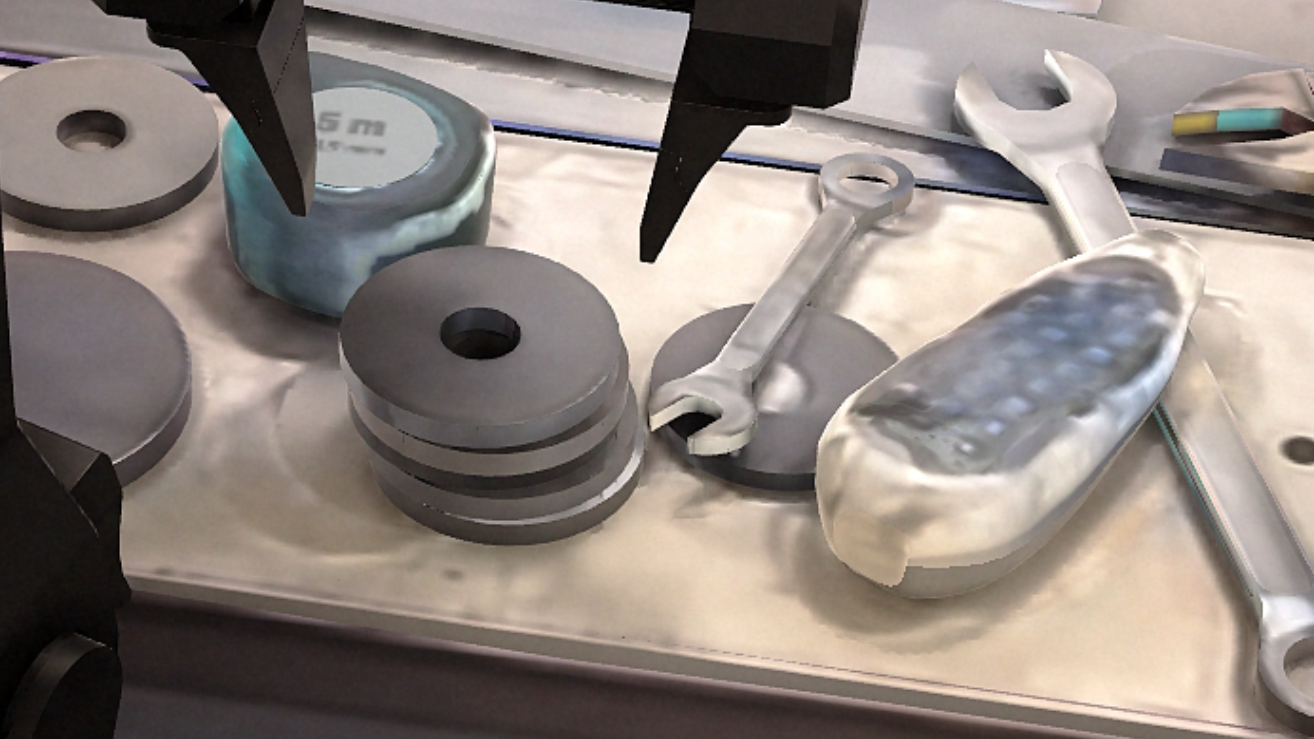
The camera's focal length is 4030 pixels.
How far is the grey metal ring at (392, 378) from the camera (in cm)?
106.5
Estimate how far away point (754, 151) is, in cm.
120.7
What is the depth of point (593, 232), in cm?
116.2
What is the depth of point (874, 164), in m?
1.186
